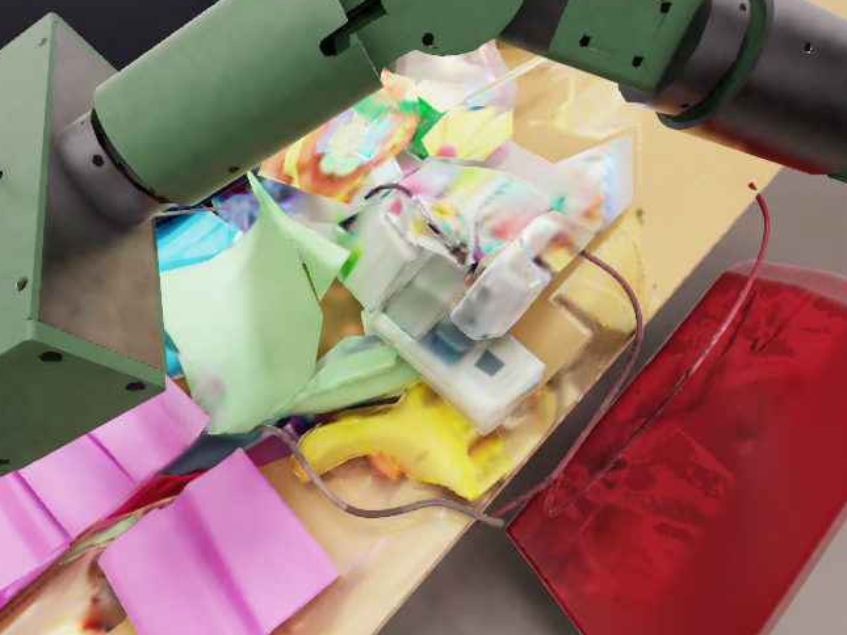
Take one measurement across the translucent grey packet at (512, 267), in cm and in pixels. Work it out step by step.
True size ~ 4.1 cm
Opposite edges: (498, 254), (539, 292)
Size in pixels = sqrt((539 - 498)**2 + (292 - 254)**2) = 56 px
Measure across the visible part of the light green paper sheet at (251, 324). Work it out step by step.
True size ~ 14.5 cm
Opposite edges: (181, 365), (336, 276)
Size in pixels = sqrt((336 - 181)**2 + (365 - 276)**2) = 179 px
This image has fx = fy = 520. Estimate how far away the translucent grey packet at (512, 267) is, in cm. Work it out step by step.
Distance = focal length * true size / size in pixels = 520 * 4.1 / 56 = 38.1 cm
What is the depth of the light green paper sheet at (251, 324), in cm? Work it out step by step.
Distance = focal length * true size / size in pixels = 520 * 14.5 / 179 = 42.1 cm
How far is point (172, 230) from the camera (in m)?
0.454
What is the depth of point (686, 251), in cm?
48.8
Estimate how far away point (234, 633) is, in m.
0.316
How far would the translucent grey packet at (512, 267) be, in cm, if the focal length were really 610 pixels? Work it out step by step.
Distance = focal length * true size / size in pixels = 610 * 4.1 / 56 = 44.7 cm
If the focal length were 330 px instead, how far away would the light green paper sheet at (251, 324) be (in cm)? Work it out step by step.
Distance = focal length * true size / size in pixels = 330 * 14.5 / 179 = 26.7 cm
